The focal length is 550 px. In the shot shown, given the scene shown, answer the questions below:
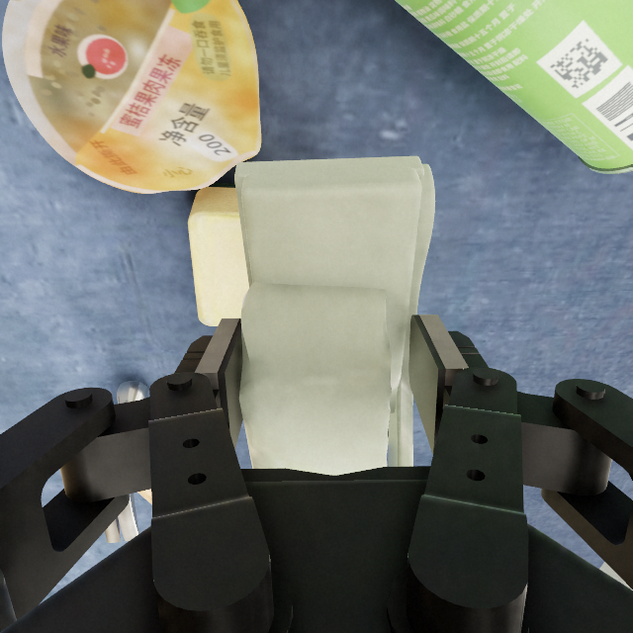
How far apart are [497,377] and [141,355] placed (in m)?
0.298

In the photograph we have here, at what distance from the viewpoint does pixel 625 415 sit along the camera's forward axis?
0.096 metres

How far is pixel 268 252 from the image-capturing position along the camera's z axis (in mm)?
136

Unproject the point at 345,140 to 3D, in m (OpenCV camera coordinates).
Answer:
(0.015, -0.087, 0.273)

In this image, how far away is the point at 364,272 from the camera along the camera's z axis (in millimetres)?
141

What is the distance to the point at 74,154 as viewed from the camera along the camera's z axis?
23.6cm

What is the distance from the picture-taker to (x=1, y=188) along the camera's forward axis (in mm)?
286

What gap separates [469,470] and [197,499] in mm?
36

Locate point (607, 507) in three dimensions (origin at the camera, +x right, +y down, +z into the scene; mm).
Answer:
(54, 36, 103)

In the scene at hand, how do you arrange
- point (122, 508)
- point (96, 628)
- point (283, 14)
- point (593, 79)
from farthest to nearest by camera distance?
point (283, 14) → point (593, 79) → point (122, 508) → point (96, 628)

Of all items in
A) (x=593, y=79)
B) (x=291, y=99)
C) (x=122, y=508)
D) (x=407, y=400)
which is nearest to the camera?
(x=122, y=508)

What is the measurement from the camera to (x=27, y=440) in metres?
0.093

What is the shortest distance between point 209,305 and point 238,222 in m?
0.055

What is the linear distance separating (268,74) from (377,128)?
0.058 m

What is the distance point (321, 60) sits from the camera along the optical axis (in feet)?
0.817

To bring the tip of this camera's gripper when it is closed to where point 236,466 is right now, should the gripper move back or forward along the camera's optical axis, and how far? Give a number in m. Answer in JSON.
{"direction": "back", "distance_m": 0.075}

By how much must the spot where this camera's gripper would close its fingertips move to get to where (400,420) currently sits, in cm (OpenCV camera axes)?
(2.3, 2.2, 2.2)

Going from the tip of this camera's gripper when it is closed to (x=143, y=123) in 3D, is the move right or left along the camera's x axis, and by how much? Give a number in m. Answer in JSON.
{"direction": "left", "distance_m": 0.075}

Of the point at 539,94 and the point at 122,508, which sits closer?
the point at 122,508

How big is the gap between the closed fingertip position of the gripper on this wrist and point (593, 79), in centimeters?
13.8

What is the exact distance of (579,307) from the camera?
1.129ft

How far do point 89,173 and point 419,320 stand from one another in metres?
0.172

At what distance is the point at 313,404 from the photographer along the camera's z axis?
0.138 m

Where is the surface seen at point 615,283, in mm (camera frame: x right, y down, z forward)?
(181, -20, 333)

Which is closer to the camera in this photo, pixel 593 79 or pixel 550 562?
pixel 550 562

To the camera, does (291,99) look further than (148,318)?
No

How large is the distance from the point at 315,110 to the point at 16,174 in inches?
6.16
